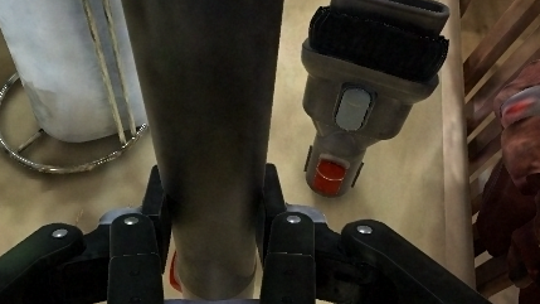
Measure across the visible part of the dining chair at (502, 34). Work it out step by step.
Actual span ≈ 2.4 cm
Opposite edges: (492, 26), (512, 43)
Apparent span = sqrt((512 - 492)^2 + (43 - 26)^2) = 26 px
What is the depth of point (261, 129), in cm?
12.9
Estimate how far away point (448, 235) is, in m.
0.357
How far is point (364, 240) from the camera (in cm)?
13.5
